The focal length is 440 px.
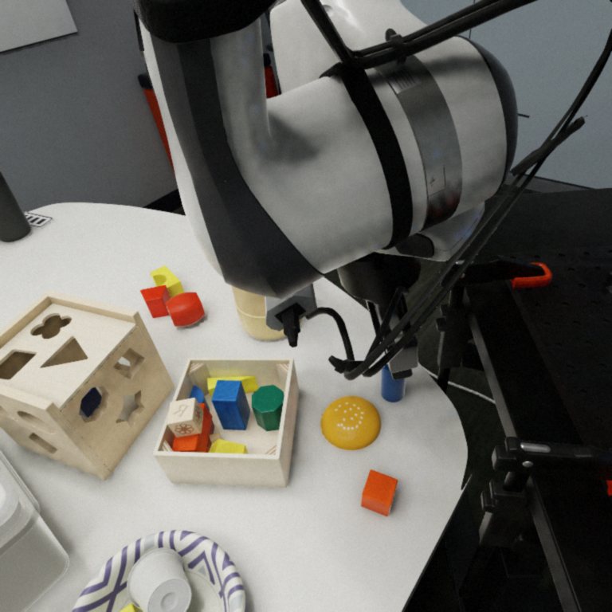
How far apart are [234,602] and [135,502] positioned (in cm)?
17.2

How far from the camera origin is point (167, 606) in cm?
36.2

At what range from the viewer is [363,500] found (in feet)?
1.435

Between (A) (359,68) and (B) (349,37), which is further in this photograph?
(B) (349,37)

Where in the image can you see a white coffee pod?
(162, 585)

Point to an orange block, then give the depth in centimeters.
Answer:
(378,500), 42.7 centimeters

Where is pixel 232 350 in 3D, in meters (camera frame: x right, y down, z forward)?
(-0.105, 0.063, 0.632)

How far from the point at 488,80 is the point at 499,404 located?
0.274 meters

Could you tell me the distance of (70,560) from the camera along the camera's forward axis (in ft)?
1.446

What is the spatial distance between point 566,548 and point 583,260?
0.303 meters

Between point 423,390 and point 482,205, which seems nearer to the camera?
point 482,205

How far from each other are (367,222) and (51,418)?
0.369 m

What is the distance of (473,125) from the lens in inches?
8.07

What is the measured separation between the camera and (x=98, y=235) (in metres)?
0.908

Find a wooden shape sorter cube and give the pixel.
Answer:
(80, 343)

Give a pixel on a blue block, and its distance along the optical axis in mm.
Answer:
[230,396], 492 mm

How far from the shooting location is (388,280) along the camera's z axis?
14.71 inches

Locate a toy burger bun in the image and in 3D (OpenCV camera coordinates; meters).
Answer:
(362, 425), at (0.065, 0.136, 0.505)

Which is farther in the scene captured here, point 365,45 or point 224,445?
point 224,445

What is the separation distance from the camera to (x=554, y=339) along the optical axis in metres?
0.393

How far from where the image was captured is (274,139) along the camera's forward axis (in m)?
0.191

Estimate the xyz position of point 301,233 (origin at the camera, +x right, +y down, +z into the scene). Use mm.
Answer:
(-2, -34, 205)
